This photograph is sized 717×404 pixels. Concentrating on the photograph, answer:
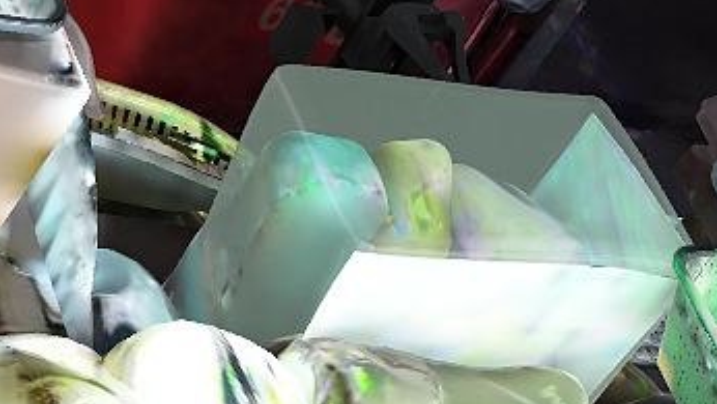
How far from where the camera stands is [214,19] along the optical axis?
2.754m

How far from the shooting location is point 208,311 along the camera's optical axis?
122.2cm

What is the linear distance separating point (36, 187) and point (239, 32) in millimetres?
1606

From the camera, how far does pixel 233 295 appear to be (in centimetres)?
119.8

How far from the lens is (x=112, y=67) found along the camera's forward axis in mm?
2814

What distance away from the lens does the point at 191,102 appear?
2.869m

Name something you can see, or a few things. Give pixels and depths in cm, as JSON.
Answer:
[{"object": "translucent plastic container", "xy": [332, 183], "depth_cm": 109.5}]

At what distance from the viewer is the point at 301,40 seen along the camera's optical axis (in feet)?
4.843

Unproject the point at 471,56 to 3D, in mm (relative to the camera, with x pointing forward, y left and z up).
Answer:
(3166, -182, 233)

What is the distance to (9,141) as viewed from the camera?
103.0 centimetres

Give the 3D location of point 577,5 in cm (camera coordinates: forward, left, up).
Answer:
(299.1, -33.2, 29.9)

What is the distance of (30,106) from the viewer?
1014 millimetres

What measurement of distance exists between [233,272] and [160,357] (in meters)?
0.164
